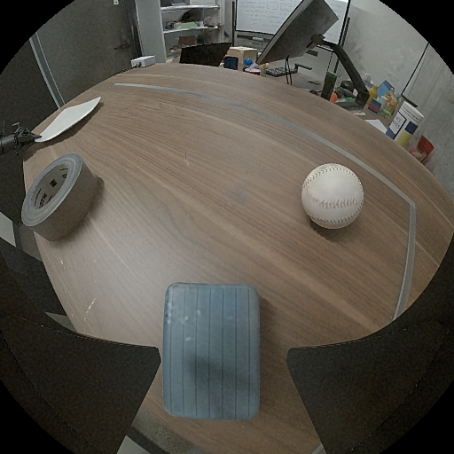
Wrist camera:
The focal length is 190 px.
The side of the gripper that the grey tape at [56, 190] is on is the left.
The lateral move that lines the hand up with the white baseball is 10.0 cm right.
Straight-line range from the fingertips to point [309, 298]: 12.3 cm.
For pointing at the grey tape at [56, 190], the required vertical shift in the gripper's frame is up.
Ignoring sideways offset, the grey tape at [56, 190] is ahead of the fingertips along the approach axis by 15.6 cm.
